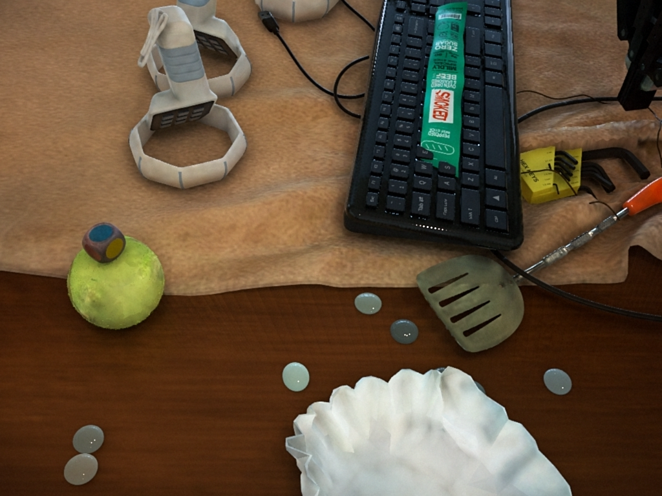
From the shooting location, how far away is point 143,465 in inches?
17.80

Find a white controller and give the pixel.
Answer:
(193, 101)

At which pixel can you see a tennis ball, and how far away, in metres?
[115,297], 0.472 metres

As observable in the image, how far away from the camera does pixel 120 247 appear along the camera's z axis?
0.472 m

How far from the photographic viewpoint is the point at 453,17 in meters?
0.728

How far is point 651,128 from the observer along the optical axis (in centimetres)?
63.8

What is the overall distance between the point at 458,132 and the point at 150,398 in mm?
327

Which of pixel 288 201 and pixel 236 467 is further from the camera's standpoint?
pixel 288 201

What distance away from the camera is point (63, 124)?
2.073 feet

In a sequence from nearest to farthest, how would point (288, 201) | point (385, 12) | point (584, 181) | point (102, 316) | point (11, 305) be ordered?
point (102, 316) → point (11, 305) → point (288, 201) → point (584, 181) → point (385, 12)

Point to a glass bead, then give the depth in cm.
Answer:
(372,303), 53.3 cm

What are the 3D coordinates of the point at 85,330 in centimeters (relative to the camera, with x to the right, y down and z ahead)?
(-17.3, 5.9, 51.2)

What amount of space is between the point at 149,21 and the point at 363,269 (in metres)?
0.247

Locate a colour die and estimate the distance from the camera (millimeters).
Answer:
(101, 241), 458 millimeters

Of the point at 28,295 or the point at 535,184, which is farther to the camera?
the point at 535,184

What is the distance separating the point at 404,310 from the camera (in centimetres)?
53.9

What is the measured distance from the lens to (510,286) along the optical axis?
0.549 metres

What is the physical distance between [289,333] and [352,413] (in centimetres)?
8.9

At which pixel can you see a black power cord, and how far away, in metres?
(553, 290), 0.537 metres

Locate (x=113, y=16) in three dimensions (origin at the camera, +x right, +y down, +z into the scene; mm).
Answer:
(-224, -239, 749)

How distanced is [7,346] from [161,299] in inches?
4.27

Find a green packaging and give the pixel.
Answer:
(439,69)

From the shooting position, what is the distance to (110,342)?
50.7 cm
